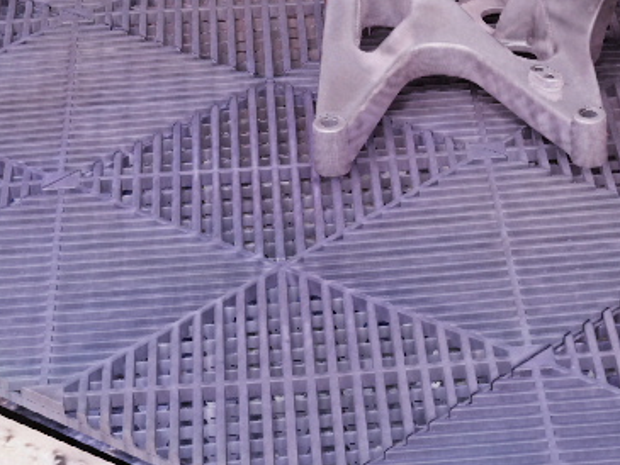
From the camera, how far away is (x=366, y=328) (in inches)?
64.94

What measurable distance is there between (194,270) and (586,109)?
28.5cm

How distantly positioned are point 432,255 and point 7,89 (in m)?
0.41

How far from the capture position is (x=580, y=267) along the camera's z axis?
169.5 cm

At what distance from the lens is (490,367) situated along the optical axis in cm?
158.4

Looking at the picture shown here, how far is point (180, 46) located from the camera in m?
2.03

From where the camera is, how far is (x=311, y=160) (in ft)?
6.06

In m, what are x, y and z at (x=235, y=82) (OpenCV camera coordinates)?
(-0.052, -0.106, 1.967)

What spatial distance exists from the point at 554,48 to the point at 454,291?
287mm

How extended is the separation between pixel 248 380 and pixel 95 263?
188 mm

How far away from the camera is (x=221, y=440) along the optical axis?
1.53 meters

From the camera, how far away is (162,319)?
1.67 metres

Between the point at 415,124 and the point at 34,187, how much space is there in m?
0.26

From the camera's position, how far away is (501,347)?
1.60m

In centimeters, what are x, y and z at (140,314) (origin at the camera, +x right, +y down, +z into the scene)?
(-10.2, 4.9, 167.3)

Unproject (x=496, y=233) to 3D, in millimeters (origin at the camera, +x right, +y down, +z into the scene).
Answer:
(117, 0, 1741)

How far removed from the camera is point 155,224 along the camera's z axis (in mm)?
1786
